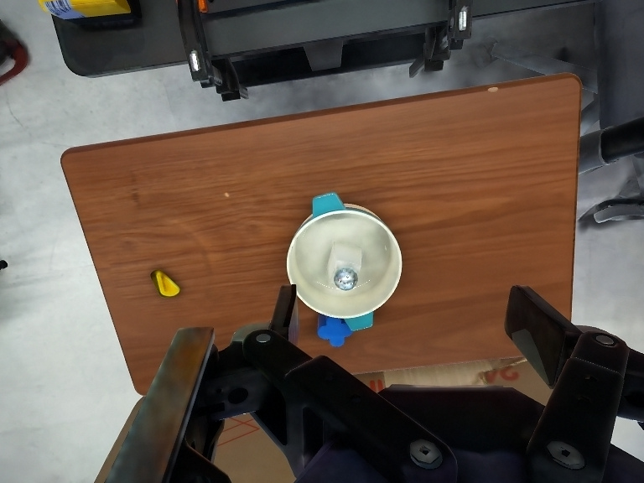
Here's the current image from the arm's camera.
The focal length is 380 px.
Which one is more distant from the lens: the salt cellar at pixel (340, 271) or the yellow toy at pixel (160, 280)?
yellow toy
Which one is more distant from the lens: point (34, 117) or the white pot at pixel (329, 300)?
point (34, 117)
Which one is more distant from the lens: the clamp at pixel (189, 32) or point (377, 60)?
point (377, 60)
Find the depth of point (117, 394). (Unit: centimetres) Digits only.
146.6
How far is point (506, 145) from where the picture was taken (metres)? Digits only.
0.430
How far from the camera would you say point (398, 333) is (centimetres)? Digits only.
50.0
